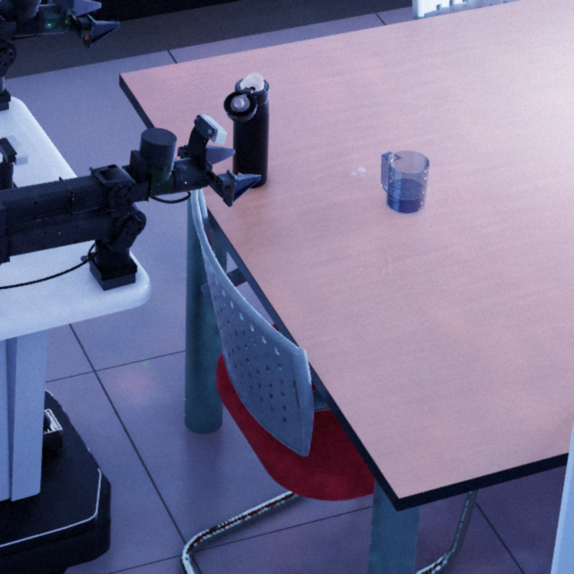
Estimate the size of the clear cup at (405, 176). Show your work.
True span ≈ 12.1 cm
Edges: (405, 150), (405, 216)
Span in pixels = 216 - 150 = 66 px
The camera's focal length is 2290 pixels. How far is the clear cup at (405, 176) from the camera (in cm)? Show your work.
Depth = focal length * true span / span in pixels = 2290 * 12.1 / 66 = 419.8 cm
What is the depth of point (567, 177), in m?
4.316
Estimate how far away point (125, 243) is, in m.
3.940
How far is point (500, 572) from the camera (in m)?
4.531
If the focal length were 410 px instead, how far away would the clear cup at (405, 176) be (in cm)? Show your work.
Depth = focal length * true span / span in pixels = 410 * 12.1 / 66 = 75.2 cm
